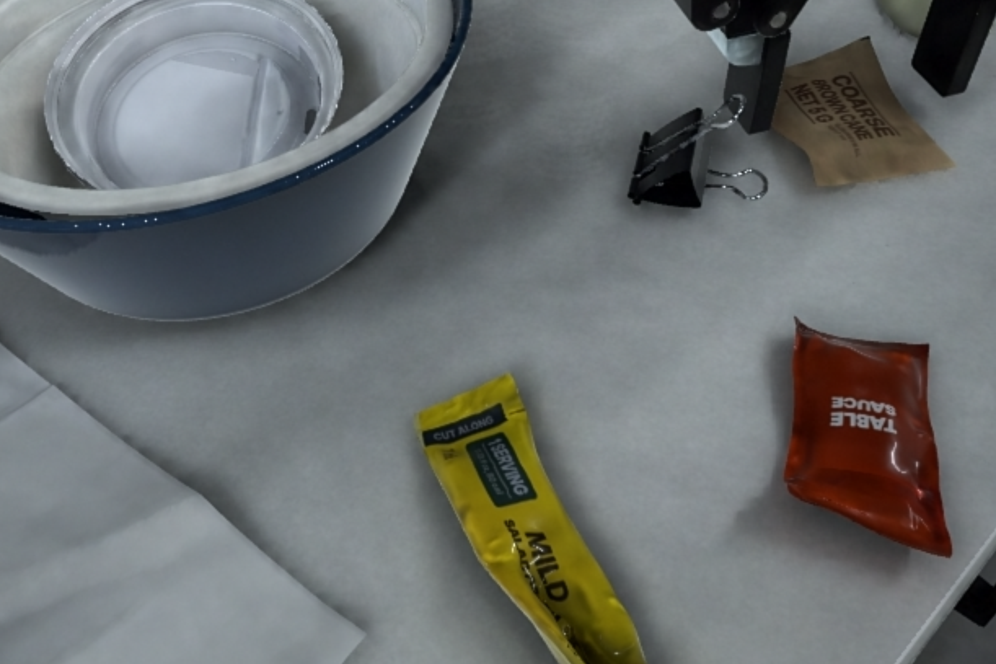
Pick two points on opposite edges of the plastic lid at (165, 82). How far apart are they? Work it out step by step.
Actual size ≈ 9.3 cm
Endpoints: (44, 113), (335, 40)
Size in the image = √((335 − 44)² + (113 − 40)²) = 300 px
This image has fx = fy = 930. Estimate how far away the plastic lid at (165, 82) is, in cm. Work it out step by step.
Distance = focal length × actual size ÷ size in the image = 930 × 9.3 ÷ 300 = 28.8 cm
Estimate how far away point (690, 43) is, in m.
0.355
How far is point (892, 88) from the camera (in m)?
0.325
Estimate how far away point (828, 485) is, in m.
0.215
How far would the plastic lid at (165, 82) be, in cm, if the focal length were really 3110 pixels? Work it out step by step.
Distance = focal length × actual size ÷ size in the image = 3110 × 9.3 ÷ 300 = 96.4 cm
